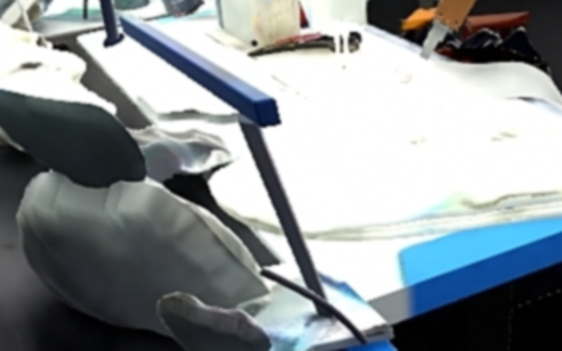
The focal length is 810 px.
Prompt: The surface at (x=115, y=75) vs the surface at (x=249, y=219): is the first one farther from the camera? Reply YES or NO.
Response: YES

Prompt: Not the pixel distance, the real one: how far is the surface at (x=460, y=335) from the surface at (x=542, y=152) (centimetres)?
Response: 25 cm

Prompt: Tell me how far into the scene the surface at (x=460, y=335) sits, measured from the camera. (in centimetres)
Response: 102 cm

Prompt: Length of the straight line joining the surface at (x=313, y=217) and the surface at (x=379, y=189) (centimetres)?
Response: 10 cm

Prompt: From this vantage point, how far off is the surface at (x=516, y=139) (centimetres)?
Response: 106 cm

